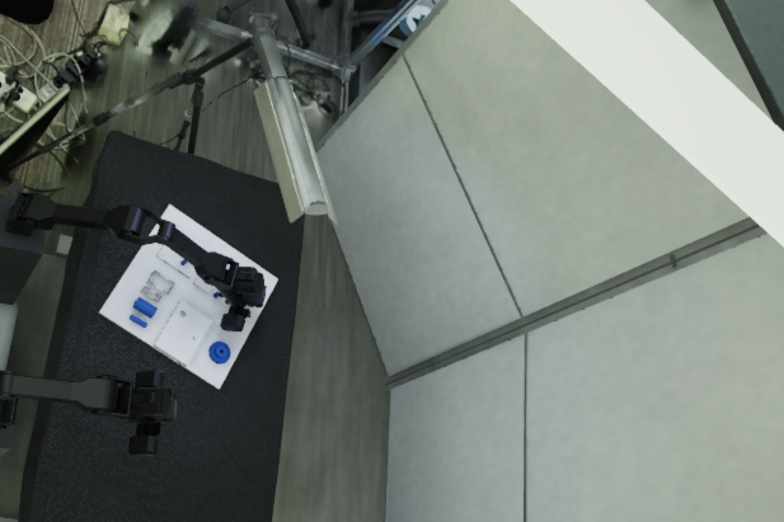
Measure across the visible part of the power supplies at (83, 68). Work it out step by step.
Actual size: about 18.9 cm
Endpoints: (61, 71), (109, 66)
Size in the image = sqrt((109 - 61)^2 + (71 - 66)^2) = 48 px
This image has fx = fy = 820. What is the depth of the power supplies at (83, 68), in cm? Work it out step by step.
Distance from the camera = focal length * actual size / size in the image = 820 * 18.9 / 48 = 322.9 cm
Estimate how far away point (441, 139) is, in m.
2.631
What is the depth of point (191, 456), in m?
2.156
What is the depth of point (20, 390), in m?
1.586
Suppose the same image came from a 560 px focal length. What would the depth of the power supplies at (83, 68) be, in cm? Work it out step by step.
Distance from the camera = focal length * actual size / size in the image = 560 * 18.9 / 48 = 220.5 cm
